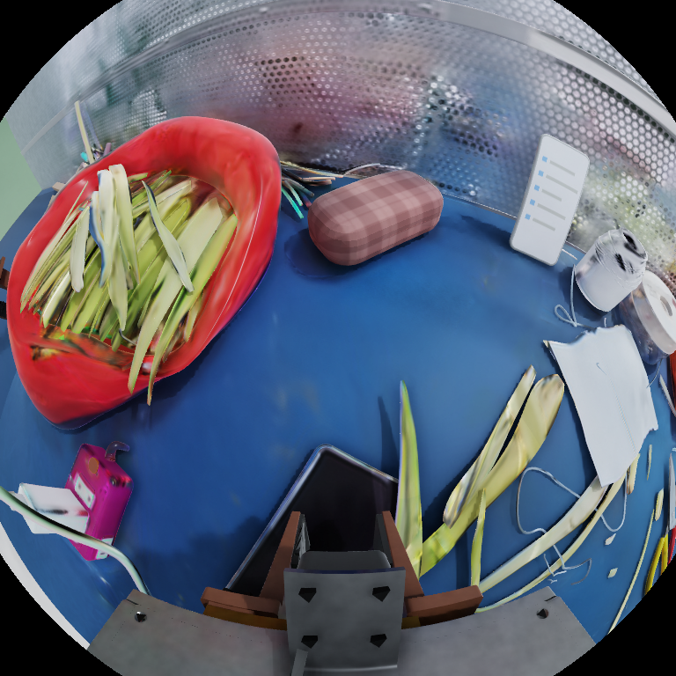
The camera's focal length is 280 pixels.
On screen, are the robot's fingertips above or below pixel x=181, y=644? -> above
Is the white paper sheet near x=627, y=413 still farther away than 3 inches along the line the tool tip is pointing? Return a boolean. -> false
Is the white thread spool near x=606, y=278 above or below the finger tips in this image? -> above
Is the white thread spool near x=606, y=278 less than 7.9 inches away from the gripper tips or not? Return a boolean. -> false
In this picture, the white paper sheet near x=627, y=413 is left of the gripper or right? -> right
